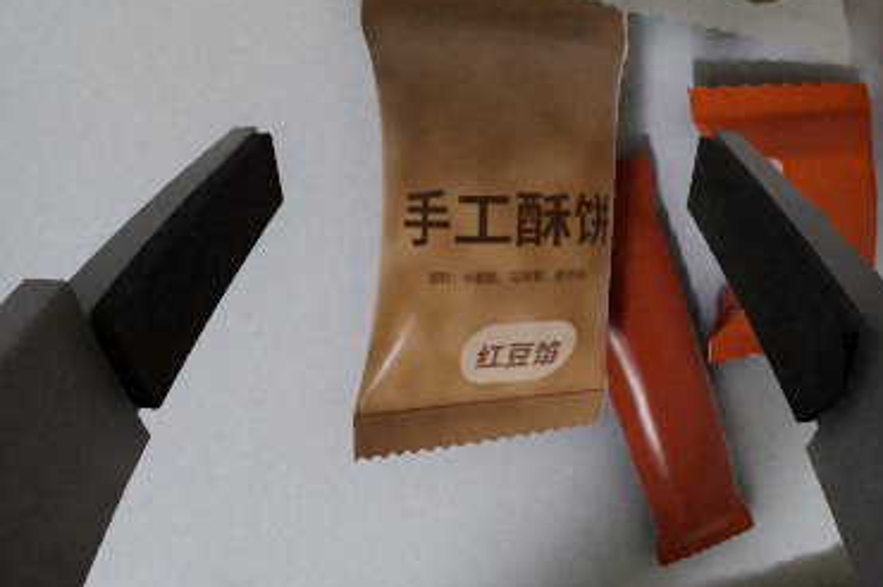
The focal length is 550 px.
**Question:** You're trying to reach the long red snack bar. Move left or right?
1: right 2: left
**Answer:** 1

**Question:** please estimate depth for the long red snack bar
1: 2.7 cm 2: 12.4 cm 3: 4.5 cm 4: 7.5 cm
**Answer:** 2

